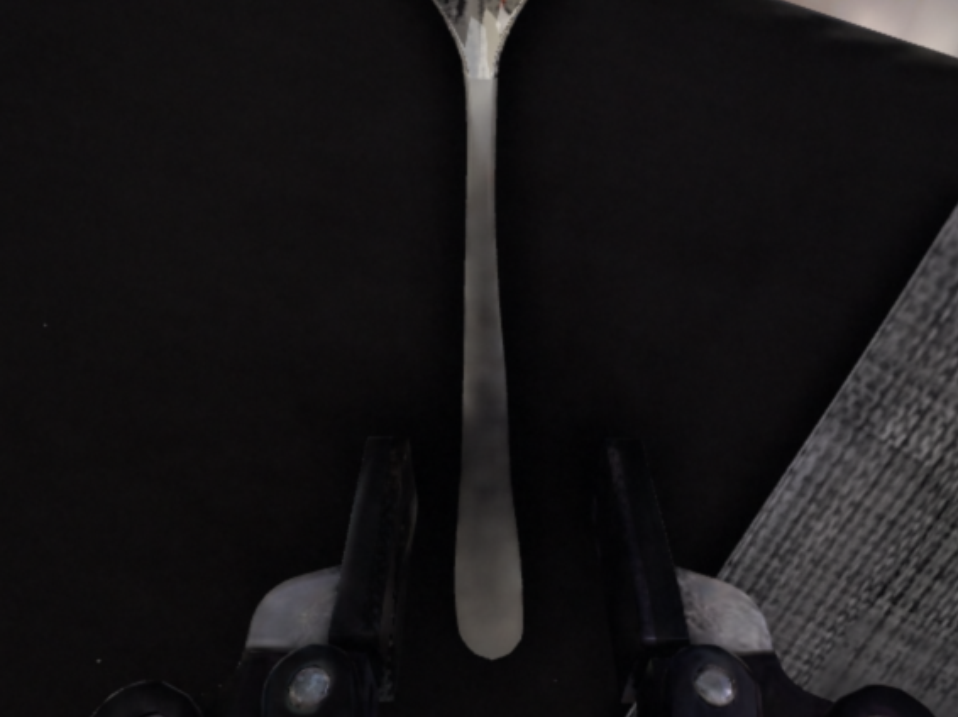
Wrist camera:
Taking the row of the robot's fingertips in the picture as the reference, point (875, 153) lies above it.
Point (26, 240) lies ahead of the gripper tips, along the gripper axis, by 0.03 metres.
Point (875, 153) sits 0.09 metres from the gripper's fingertips.
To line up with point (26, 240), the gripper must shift left.
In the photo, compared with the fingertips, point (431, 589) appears lower.
